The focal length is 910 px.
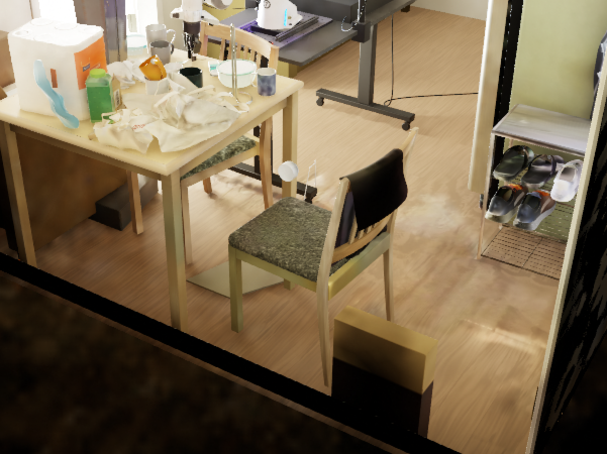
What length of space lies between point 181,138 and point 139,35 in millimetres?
1039

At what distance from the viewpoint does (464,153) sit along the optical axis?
15.899 feet

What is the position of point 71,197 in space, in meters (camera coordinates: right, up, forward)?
(-1.029, 0.132, 4.017)

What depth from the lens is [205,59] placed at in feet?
12.768

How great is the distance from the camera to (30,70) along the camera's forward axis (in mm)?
3331

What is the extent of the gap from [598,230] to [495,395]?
2.734 ft

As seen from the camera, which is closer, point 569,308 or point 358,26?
point 569,308

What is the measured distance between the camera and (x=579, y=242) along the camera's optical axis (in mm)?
2521

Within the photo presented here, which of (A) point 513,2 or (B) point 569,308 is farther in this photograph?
(A) point 513,2

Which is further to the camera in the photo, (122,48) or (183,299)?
(122,48)

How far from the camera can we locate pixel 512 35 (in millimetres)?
3818

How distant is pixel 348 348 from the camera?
9.766 ft

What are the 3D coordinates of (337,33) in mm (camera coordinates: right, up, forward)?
(157, 884, 4158)

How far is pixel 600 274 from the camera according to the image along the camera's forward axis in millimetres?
3027

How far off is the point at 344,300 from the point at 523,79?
120.8cm

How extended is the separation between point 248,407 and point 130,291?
832 mm

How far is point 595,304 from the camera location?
3.123 meters
